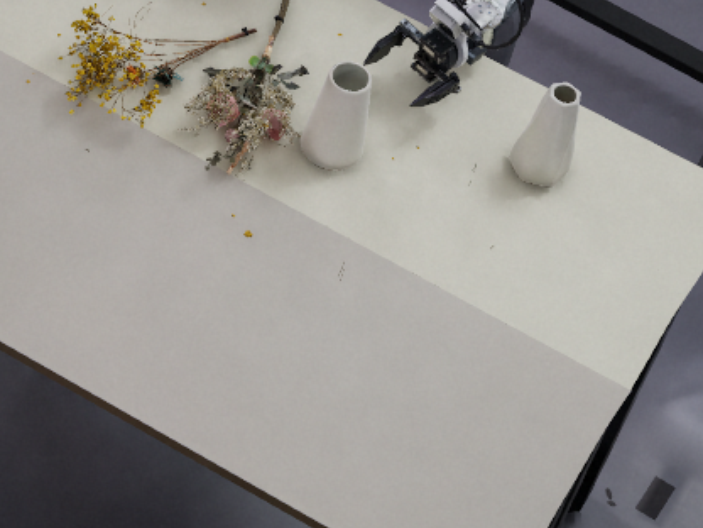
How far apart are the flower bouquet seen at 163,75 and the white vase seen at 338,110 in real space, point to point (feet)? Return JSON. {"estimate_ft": 0.8}
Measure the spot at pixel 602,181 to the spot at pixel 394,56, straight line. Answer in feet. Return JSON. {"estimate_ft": 1.1}
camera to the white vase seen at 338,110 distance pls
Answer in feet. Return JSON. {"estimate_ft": 10.3}
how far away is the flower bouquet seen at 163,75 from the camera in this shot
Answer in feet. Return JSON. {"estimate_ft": 10.7}
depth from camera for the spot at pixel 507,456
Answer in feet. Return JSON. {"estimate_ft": 9.9}
